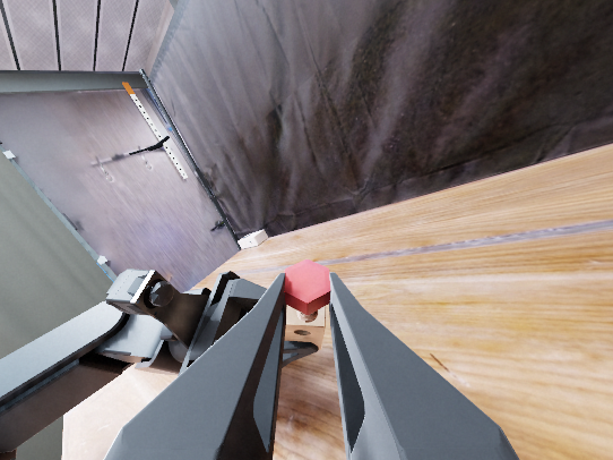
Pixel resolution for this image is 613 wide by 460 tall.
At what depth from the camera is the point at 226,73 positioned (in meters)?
0.72

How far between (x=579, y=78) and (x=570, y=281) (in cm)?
41.3

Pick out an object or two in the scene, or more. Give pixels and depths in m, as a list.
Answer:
- red screw [301, 294]: 0.096 m

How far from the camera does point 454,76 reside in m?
0.45

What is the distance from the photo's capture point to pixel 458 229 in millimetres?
365

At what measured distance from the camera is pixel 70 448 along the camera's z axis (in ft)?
1.11

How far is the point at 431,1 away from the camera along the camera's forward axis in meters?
0.42

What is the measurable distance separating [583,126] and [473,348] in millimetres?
506

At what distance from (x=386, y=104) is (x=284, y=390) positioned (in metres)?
0.61

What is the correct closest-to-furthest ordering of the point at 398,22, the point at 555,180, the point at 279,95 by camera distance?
the point at 555,180 < the point at 398,22 < the point at 279,95

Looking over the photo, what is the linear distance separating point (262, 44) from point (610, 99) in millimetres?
750

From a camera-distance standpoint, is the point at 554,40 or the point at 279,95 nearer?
the point at 554,40

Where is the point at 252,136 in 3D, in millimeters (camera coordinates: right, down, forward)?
(-196, -340, 788)

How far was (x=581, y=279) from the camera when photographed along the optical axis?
0.20 metres

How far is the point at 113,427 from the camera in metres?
0.33

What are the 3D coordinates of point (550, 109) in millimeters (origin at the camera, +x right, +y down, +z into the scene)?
(457, -225, 406)

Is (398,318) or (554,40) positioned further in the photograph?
(554,40)

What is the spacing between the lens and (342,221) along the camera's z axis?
695mm
